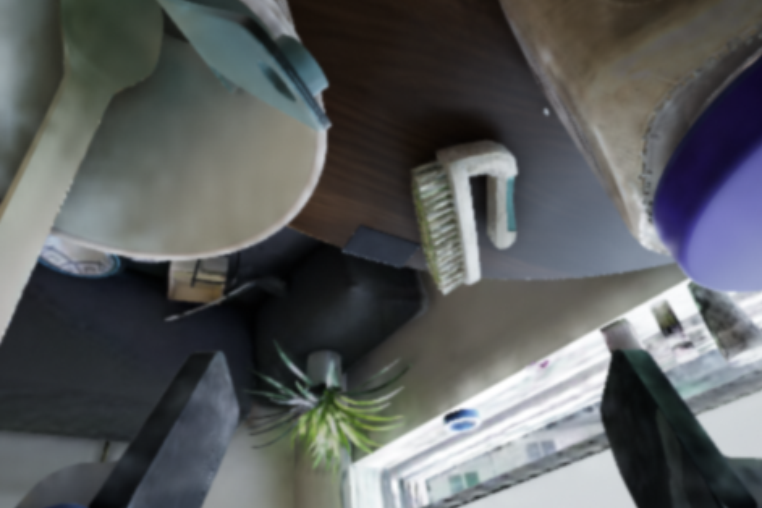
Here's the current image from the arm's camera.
How far forward until the jaws are level with the point at (484, 28)? No need to be exact. Don't use digits.
Sixteen centimetres.
How far forward is the point at (201, 128), measured from the fingertips along where the gripper points? No need to be exact. Don't use digits.
Eight centimetres.
Can you confirm the jaws are lined up with the point at (484, 28) to within 3 centimetres? (yes/no)
No.
quick check: the point at (353, 156) left or right of the tool tip
Left.
The point at (201, 128) sideways from the fingers: how far? No need to be exact. Don't use digits.
Eight centimetres left.
